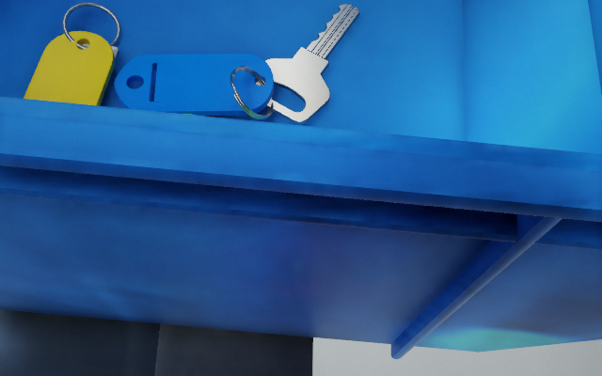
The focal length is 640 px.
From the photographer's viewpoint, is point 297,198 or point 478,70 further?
point 478,70

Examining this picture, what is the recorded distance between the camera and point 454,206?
0.250ft

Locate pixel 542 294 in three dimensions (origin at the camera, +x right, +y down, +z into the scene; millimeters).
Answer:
(46, 21, 123)

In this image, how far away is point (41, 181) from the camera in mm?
87

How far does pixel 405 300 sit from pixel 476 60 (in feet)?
0.348

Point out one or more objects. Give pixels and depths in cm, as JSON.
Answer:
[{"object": "yellow key tag", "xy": [65, 58], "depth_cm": 19.7}]

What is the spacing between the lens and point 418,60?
0.695 ft

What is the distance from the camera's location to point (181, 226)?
0.104 meters

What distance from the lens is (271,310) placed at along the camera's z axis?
0.493 feet

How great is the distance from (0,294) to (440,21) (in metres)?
0.161

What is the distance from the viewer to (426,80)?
0.685ft

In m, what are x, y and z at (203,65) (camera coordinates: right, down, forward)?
(-0.031, -0.039, 0.202)

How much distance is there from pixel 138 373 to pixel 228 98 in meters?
0.084

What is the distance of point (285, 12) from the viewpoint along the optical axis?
0.217 meters

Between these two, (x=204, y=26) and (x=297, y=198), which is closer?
(x=297, y=198)

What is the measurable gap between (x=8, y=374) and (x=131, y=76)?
0.304 feet

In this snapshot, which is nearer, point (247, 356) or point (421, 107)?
point (247, 356)

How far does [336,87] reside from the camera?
0.674 ft
